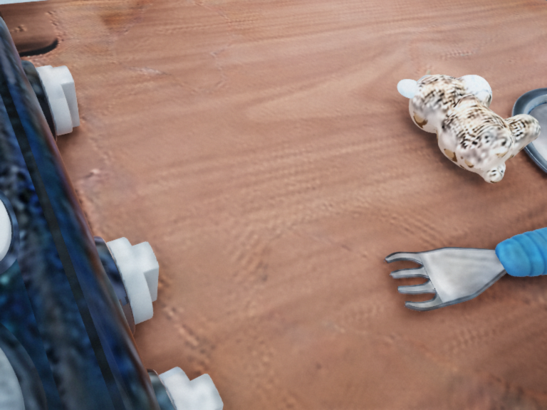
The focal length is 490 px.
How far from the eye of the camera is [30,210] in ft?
0.469

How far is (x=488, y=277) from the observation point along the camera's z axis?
0.204 m

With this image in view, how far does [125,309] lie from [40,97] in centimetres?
9.6

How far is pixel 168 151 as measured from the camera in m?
0.224

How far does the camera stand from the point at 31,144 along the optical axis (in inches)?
6.21

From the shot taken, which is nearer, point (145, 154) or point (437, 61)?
point (145, 154)

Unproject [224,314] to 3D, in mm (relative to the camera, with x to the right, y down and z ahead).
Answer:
(-18, 40, 180)

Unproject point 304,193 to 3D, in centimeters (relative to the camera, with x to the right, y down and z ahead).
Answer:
(1.4, -0.5, 22.3)

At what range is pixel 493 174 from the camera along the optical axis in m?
0.230

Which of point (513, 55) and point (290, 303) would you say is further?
point (513, 55)

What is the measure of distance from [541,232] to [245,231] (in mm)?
127

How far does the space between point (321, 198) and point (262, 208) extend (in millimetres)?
28

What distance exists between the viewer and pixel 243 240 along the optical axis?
201 mm

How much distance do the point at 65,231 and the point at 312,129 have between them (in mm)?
143

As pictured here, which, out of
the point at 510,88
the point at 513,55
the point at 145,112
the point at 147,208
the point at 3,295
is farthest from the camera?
the point at 513,55

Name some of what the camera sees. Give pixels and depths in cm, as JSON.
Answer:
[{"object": "small spotted animal toy", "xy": [464, 138], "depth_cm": 23.3}, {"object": "blue handled fork", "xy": [471, 280], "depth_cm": 20.3}]

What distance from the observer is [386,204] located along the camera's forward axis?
228mm

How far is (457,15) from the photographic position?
1.160 feet
